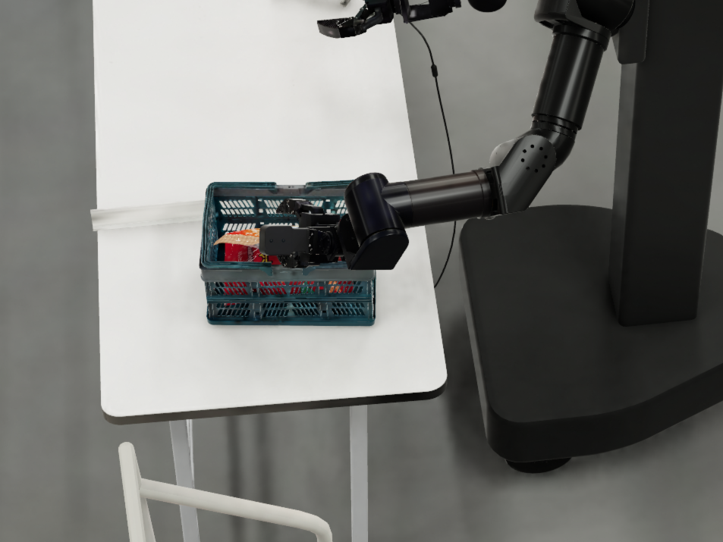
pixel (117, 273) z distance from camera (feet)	13
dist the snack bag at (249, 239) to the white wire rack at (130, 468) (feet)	3
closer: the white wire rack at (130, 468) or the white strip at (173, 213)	white wire rack
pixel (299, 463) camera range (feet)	15
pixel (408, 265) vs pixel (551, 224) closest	pixel (408, 265)
